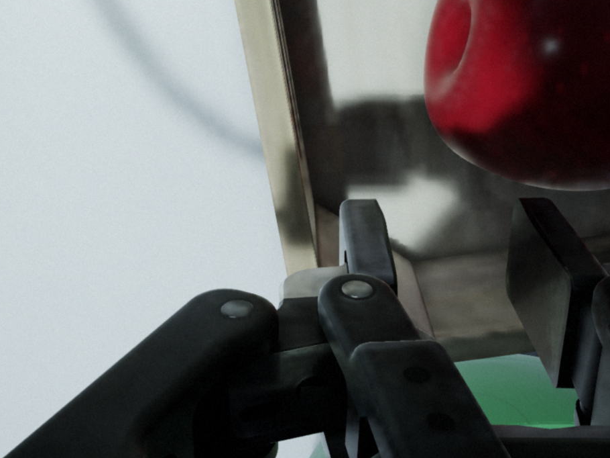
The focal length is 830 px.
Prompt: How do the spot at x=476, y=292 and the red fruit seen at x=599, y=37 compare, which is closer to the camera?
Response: the red fruit seen at x=599, y=37

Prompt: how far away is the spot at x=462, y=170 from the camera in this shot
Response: 27.1 cm

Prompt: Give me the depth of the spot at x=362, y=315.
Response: 12.0 cm

